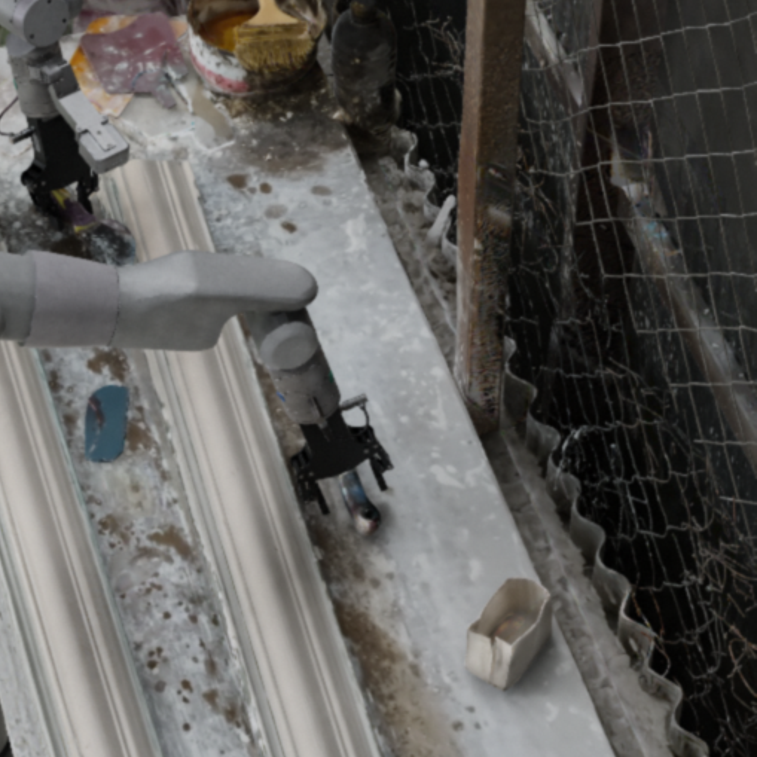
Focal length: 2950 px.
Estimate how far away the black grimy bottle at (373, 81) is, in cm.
338.5
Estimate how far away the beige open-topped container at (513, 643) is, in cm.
287.2
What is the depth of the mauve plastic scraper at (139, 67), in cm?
362.8
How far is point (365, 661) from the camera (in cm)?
291.0
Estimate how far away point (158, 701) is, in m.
2.889
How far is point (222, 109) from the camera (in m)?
3.446
